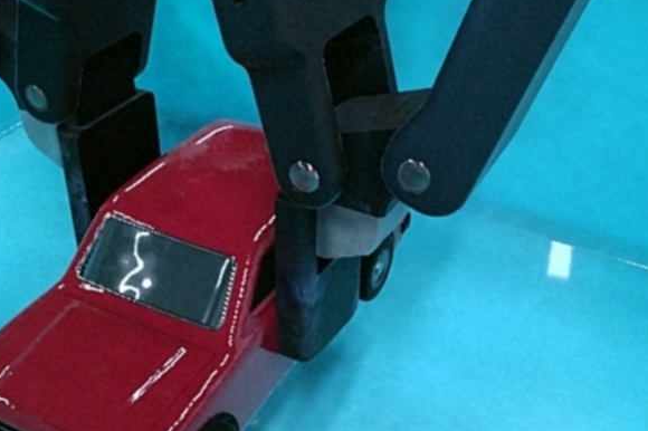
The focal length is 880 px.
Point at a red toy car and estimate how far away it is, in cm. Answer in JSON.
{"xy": [95, 383], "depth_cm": 14.6}
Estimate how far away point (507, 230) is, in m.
0.267
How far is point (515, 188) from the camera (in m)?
0.265
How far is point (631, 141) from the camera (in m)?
0.242
